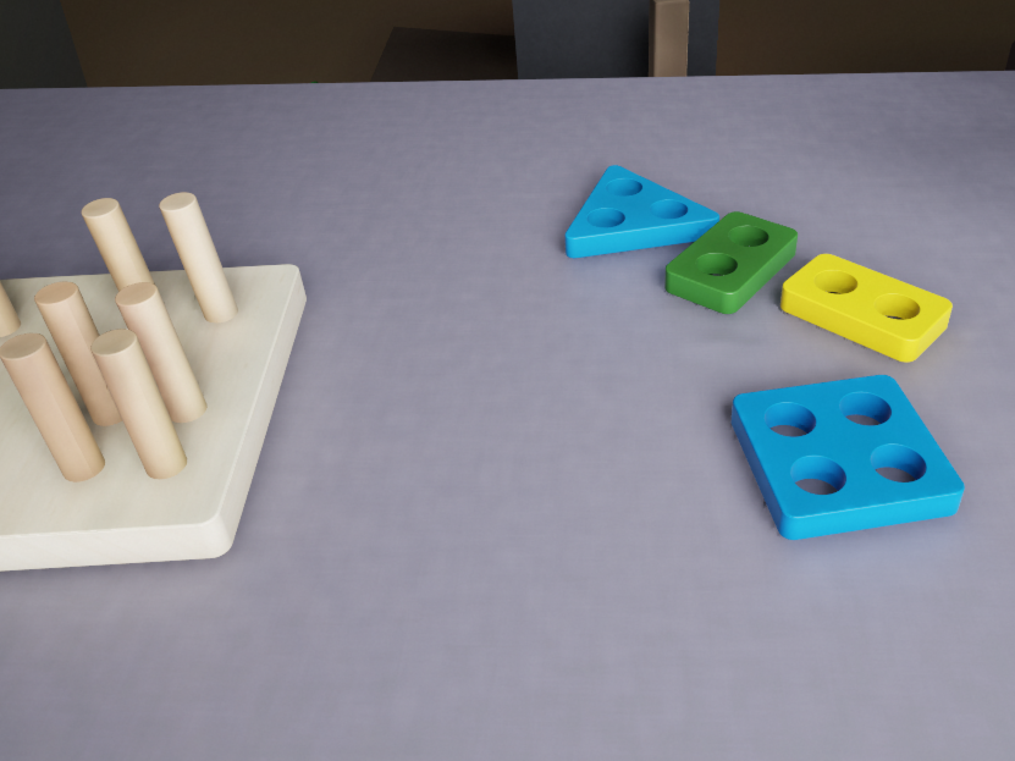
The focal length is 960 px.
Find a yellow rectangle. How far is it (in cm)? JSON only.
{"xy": [804, 293], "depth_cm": 28.4}
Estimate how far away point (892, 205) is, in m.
0.339
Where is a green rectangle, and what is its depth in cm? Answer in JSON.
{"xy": [722, 249], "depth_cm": 30.4}
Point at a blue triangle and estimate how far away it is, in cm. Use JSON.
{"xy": [635, 208], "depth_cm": 32.6}
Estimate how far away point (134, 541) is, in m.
0.217
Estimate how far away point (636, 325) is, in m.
0.289
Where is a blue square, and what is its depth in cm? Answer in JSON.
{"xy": [794, 517], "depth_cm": 21.7}
